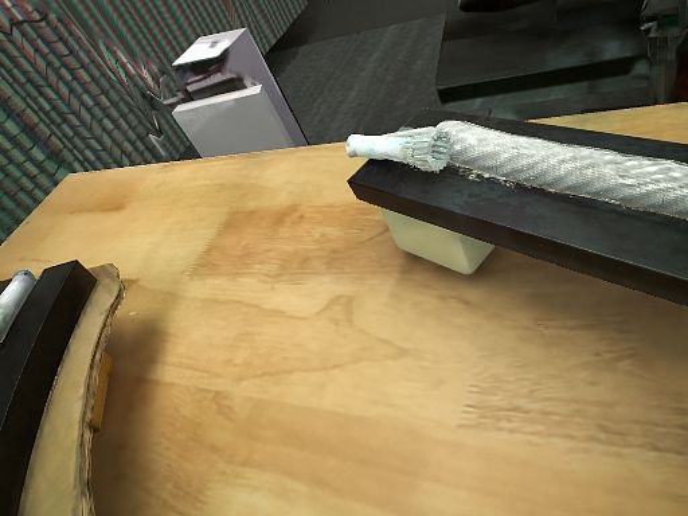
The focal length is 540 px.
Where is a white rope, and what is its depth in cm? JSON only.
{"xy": [591, 179], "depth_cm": 20.4}
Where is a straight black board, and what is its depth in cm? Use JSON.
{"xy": [469, 203], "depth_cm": 23.5}
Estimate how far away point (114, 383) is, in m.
0.336
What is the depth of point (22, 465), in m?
0.239
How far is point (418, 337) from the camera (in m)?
0.272
